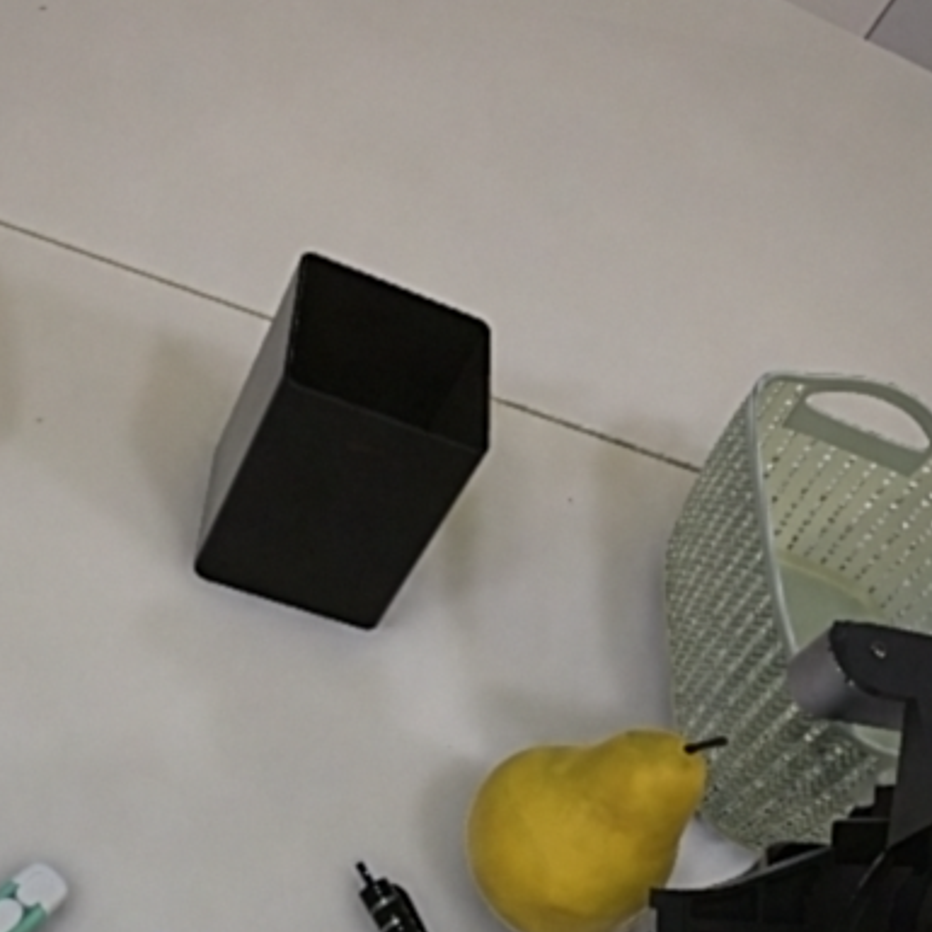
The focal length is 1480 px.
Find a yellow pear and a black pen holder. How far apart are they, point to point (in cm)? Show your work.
Yellow pear: pixel (557, 841), depth ≈ 47.8 cm
Black pen holder: pixel (332, 422), depth ≈ 48.9 cm
Gap across the image ≈ 15.6 cm
Depth gap = 48.9 - 47.8 = 1.1 cm
Total distance = √(gap across the image² + depth gap²) = √(15.6² + 1.1²) = 15.6 cm
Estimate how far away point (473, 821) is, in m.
0.498
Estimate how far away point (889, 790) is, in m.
0.425
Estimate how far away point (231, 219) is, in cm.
68.8
